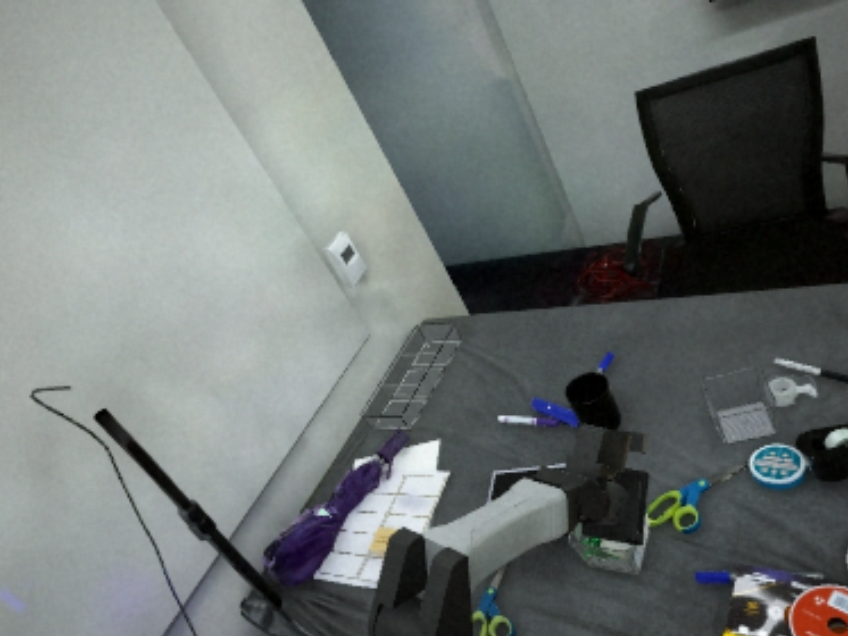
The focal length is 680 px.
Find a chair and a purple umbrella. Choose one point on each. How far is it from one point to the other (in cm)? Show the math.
Chair: at (705, 146), depth ≈ 194.0 cm
Purple umbrella: at (289, 564), depth ≈ 136.0 cm
Gap in the image plane ≈ 148.6 cm
Depth gap = 194.0 - 136.0 = 58.0 cm
Straight-line distance = sqrt(gap in the image plane^2 + depth gap^2) = sqrt(148.6^2 + 58.0^2) = 159.5 cm
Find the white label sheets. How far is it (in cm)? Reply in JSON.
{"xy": [383, 505], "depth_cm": 144.7}
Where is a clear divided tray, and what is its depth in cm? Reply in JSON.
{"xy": [394, 403], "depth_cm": 171.0}
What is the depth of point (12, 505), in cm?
109.3
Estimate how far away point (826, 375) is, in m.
1.172
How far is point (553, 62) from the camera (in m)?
2.516
